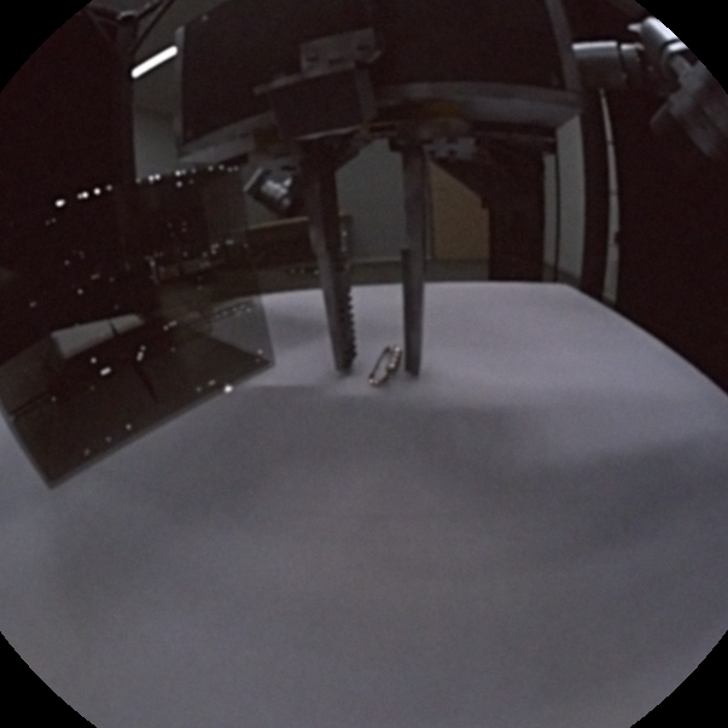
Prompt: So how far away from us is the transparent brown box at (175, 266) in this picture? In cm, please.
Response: 10.6

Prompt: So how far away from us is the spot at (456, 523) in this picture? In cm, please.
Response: 7.0

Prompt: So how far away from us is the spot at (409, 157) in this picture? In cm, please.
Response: 9.2

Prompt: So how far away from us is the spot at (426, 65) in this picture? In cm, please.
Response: 6.5

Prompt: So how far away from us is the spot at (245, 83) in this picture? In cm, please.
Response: 7.9

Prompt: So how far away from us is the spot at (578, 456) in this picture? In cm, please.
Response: 8.2

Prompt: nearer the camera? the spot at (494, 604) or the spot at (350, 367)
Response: spot at (494, 604)

